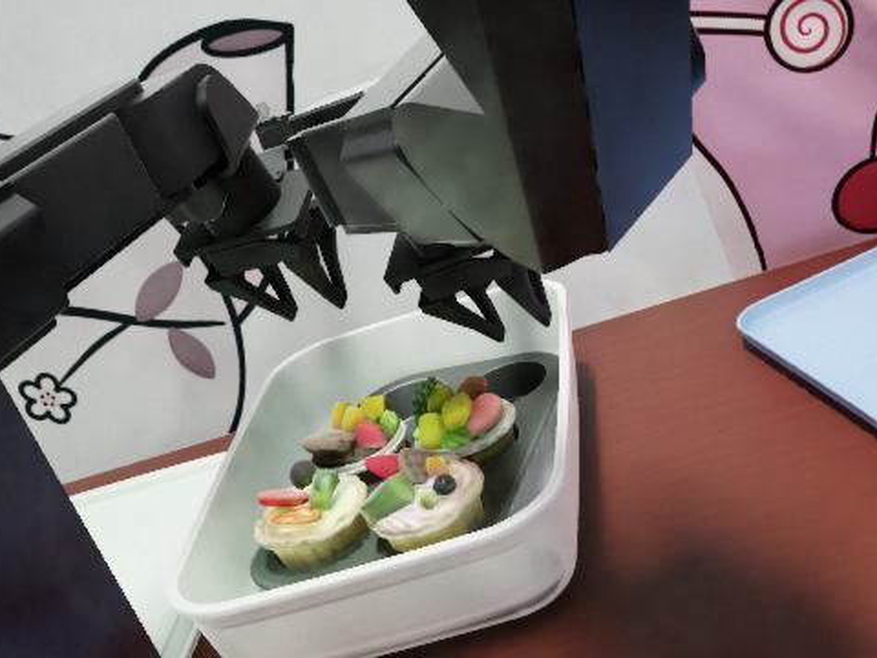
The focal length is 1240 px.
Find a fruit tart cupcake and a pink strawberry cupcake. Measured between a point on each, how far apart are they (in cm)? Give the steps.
Fruit tart cupcake: at (293, 520), depth ≈ 77.4 cm
Pink strawberry cupcake: at (435, 499), depth ≈ 74.4 cm
Difference in the image plane ≈ 9.4 cm
Depth difference = 77.4 − 74.4 = 3.0 cm
Distance = √(difference in the image plane² + depth difference²) = √(9.4² + 3.0²) = 9.9 cm
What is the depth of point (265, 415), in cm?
92.4
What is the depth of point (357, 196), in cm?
67.8
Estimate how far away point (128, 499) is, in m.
1.013
